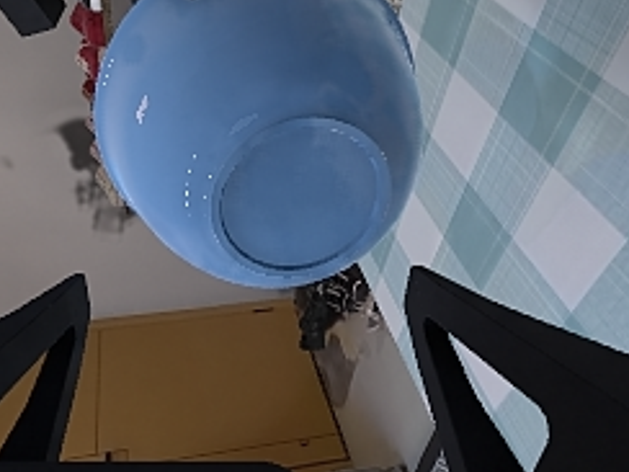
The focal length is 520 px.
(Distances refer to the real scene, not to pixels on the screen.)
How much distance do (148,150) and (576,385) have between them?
0.163 m

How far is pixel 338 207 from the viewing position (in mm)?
213

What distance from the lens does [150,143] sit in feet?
0.648

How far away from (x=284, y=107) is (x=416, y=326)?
8.7cm

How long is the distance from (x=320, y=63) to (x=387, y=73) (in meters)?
0.031

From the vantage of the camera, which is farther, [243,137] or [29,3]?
[29,3]

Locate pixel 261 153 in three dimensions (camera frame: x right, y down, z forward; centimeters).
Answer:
(-2.0, -3.1, 19.0)

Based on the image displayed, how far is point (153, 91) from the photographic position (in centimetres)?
19.7

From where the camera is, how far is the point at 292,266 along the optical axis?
0.731 ft

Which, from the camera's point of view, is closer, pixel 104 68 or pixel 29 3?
pixel 104 68

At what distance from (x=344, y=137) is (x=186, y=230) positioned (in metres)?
0.071

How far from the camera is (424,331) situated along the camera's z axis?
0.141m

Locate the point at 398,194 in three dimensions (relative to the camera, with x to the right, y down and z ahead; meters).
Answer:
(0.032, -0.018, 0.221)

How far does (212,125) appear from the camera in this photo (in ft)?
0.604

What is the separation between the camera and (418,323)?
144 mm

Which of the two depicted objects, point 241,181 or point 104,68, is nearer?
point 241,181

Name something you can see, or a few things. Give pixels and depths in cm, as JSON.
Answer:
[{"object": "light blue bowl", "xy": [266, 94], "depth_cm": 18.3}]

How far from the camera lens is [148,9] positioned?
0.219 meters
